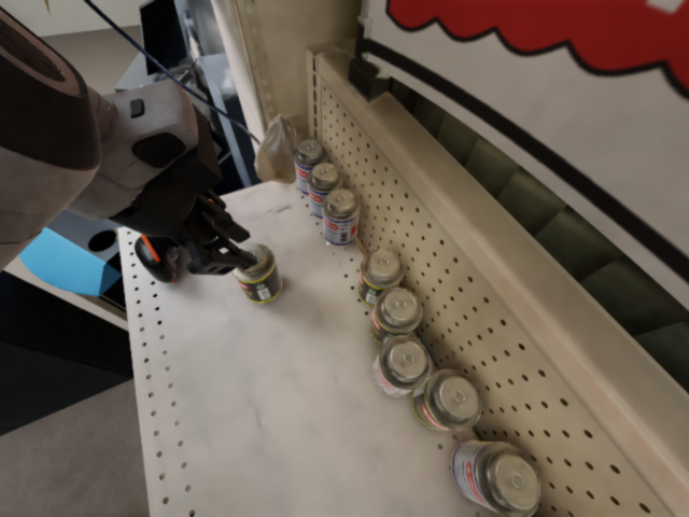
Q1. Give me the range from the camera to the shelf can at (495, 475). [centimetres] Reply in plain English.
A1. The camera depth at the shelf can at (495, 475) is 28.7 cm.

Q2. Tell me the distance from the viewpoint to pixel (32, 395). [centimetres] Reply in plain English.
A2. Seen from the camera, pixel (32, 395) lies at a depth of 114.1 cm.

Q3. Which is farther from the spot the photo was taken from, pixel (549, 234) or pixel (282, 108)? Reply in plain English.
A3. Of pixel (549, 234) and pixel (282, 108), the one farther from the camera is pixel (282, 108).

Q4. What distance separates pixel (200, 170) from the camera, in centimetres? Reply in plain English.
A4. Pixel (200, 170) lies at roughly 22.2 cm from the camera.

Q5. distance from camera to pixel (609, 501), in centimetres? Reply in plain English.
A5. The distance between the lens and pixel (609, 501) is 23.6 cm.

Q6. Estimate depth: pixel (319, 255). [centimetres] Reply in plain English.
A6. Looking through the camera, pixel (319, 255) is about 52.7 cm away.

Q7. What's the depth to pixel (71, 385), in centimetres? Reply in plain English.
A7. The camera sees pixel (71, 385) at a depth of 120.6 cm.

